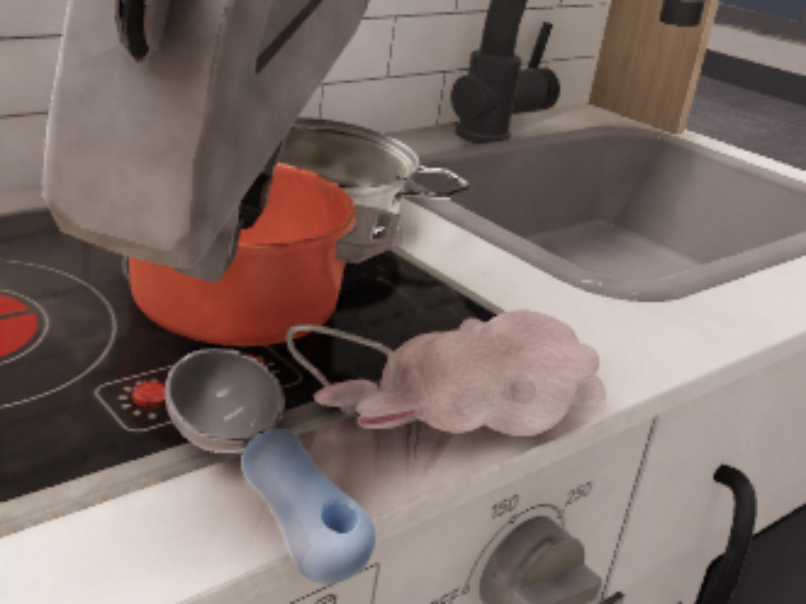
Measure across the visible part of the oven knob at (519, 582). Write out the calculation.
Actual size ≈ 4.1 cm
Edges: (482, 603), (584, 546)
Size in the image = sqrt((584 - 482)^2 + (603 - 546)^2) = 117 px
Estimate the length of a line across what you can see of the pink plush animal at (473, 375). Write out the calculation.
Actual size ≈ 8.7 cm
Edges: (324, 386), (598, 367)
Size in the image = sqrt((598 - 324)^2 + (386 - 367)^2) = 275 px
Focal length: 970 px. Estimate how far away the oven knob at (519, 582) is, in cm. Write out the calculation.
Depth = focal length * actual size / size in the image = 970 * 4.1 / 117 = 34.0 cm
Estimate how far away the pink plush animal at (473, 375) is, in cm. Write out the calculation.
Depth = focal length * actual size / size in the image = 970 * 8.7 / 275 = 30.7 cm
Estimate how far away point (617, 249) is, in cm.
62.5
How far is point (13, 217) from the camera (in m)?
0.428
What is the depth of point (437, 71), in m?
0.606
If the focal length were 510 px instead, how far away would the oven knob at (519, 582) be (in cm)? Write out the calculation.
Depth = focal length * actual size / size in the image = 510 * 4.1 / 117 = 17.9 cm
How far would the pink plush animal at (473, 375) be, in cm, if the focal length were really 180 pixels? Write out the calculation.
Depth = focal length * actual size / size in the image = 180 * 8.7 / 275 = 5.7 cm
